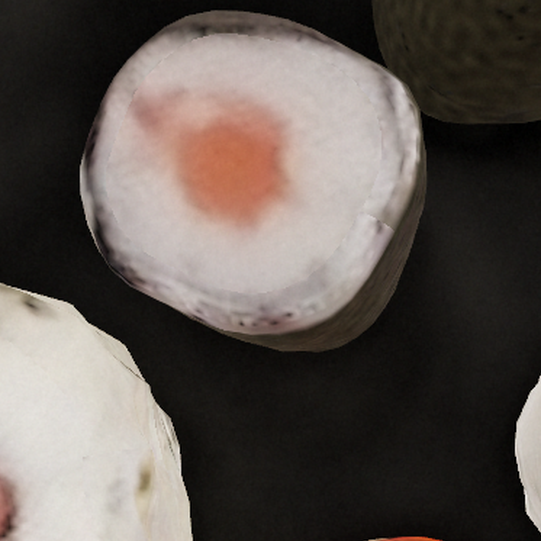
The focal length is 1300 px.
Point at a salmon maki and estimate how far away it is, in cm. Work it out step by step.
Pixel: (300, 182)
Endpoints: (97, 114), (413, 238)
Apparent size = sqrt((413 - 97)^2 + (238 - 114)^2) = 339 px
Actual size: about 3.2 cm
Distance = focal length * actual size / apparent size = 1300 * 3.2 / 339 = 12.3 cm
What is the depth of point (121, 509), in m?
0.115
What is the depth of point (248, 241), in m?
0.118
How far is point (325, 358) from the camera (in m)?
0.153
